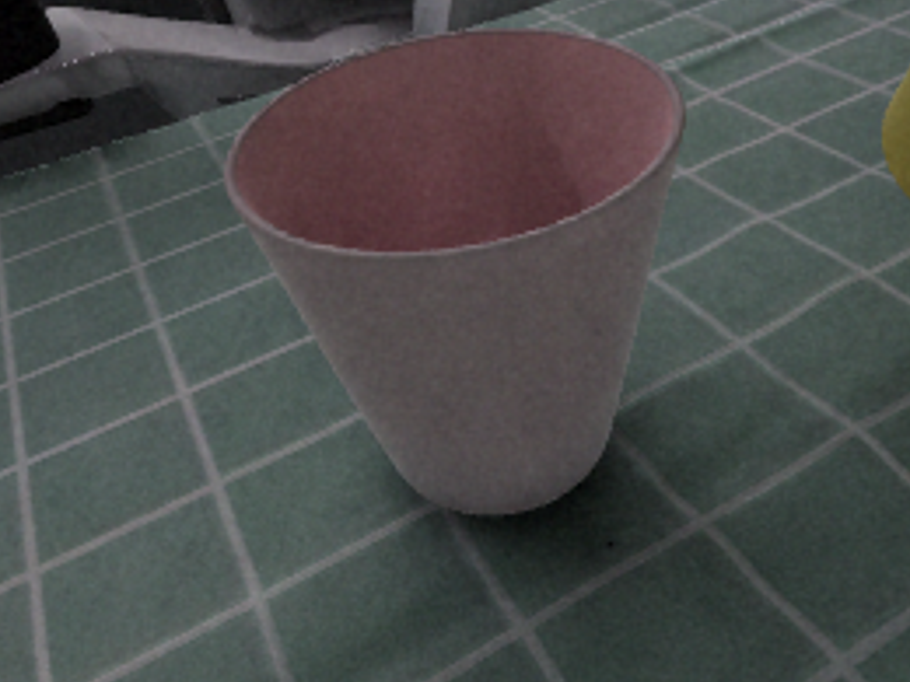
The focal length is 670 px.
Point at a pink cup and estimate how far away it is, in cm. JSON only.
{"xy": [425, 299], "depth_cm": 9.5}
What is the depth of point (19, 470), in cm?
18.8
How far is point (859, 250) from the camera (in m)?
0.204
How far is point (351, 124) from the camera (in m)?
0.139
